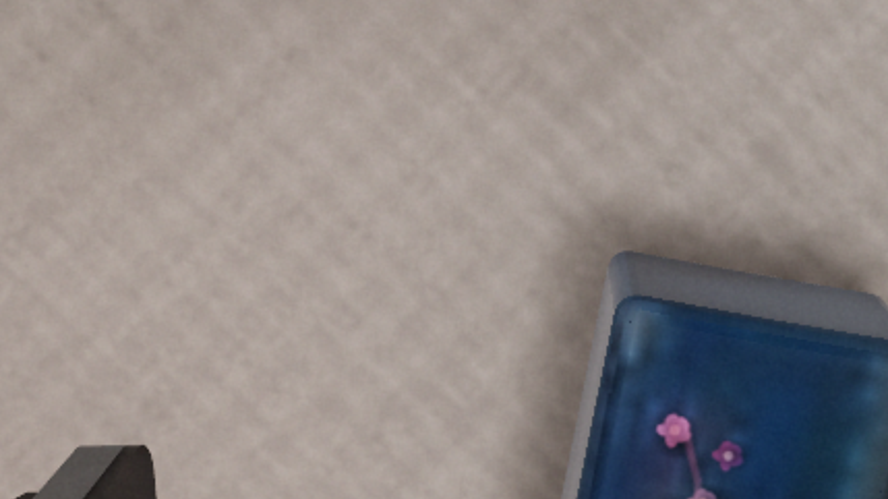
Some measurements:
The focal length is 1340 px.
Question: Estimate the left/right move needed to align the gripper with the dark blue box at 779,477.
Answer: right 1.7 inches

Question: The surface at 876,419 closer than 2 inches to the fingertips? Write 1 for yes and 0 for no.
Answer: 0

Question: Distance between end-effector fingertips and the surface at 849,454?
Answer: around 4.0 inches

Question: In the direction the gripper is pointing, how far off is the dark blue box?
Answer: around 3.3 inches

